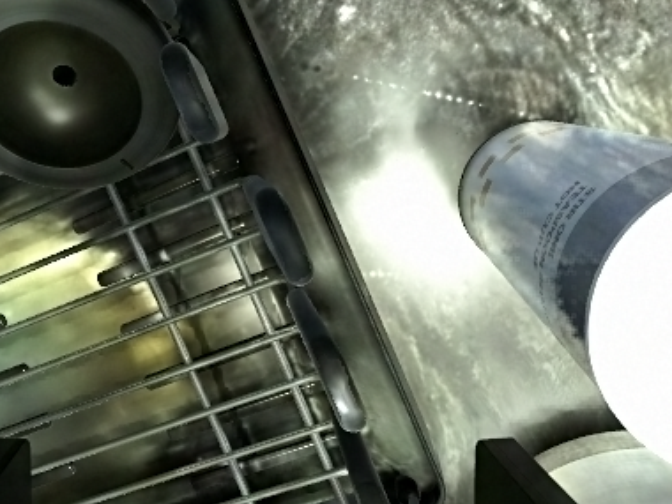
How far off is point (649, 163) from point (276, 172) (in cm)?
16.4

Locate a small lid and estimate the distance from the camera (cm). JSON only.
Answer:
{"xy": [73, 92], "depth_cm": 22.8}

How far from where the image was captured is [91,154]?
0.233m

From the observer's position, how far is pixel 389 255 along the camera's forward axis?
33.9 cm

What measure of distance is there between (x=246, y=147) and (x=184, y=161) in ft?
0.115

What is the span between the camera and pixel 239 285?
0.326 m

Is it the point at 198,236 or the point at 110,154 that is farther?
the point at 198,236

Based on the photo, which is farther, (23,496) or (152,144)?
(152,144)

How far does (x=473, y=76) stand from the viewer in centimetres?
31.6

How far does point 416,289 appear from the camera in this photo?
34.3 cm

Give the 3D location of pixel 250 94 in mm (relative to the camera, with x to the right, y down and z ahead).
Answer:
(-40, -73, 289)

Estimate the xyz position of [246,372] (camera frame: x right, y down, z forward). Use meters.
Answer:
(-0.049, 0.062, 0.340)

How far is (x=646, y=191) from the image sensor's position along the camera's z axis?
6.38 inches

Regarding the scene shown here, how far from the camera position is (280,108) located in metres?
0.276

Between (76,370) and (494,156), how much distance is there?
0.792 ft

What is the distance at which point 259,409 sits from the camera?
342 millimetres

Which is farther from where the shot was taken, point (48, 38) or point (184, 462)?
point (184, 462)

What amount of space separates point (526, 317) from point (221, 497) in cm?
18.8
